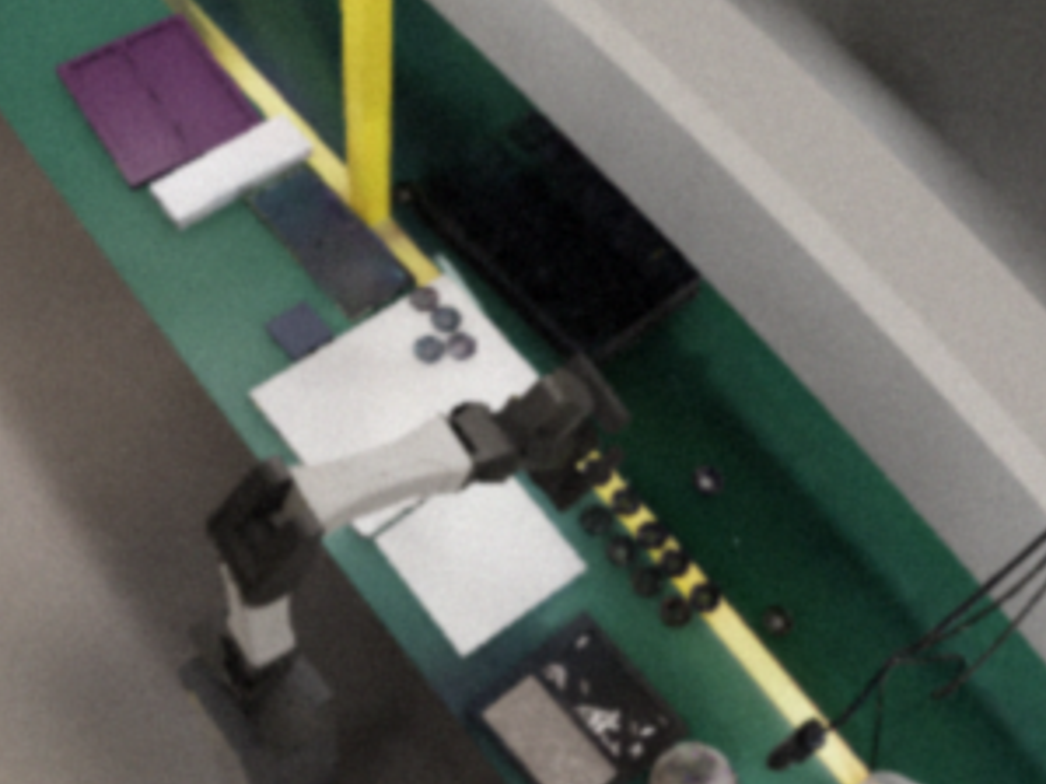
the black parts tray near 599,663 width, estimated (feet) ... 0.7
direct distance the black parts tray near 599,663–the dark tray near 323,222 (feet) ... 2.5
